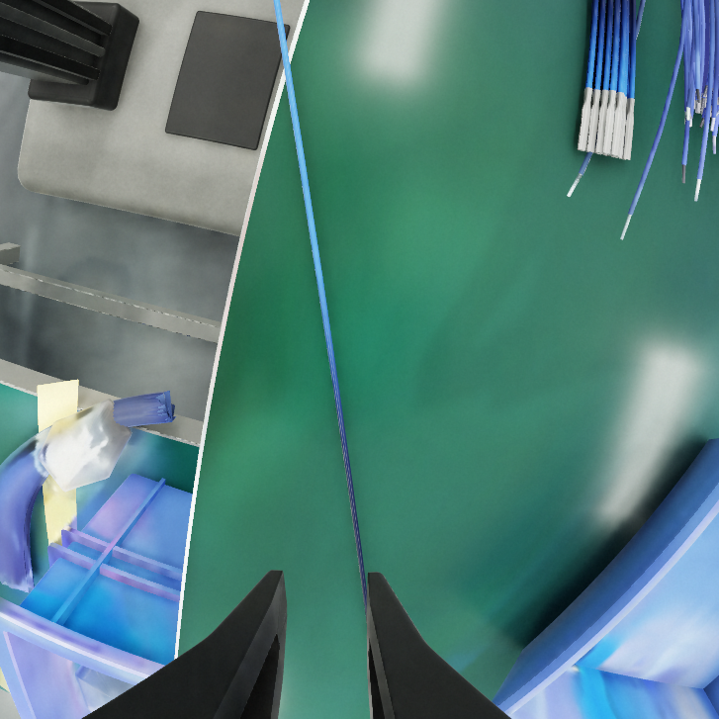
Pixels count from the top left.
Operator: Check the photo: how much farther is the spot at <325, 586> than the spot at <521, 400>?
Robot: 2.3 centimeters
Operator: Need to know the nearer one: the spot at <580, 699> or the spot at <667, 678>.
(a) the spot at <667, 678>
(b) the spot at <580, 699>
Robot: (b)
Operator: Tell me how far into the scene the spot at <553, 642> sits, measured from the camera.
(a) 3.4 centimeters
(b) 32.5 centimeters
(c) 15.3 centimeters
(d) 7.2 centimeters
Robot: (c)
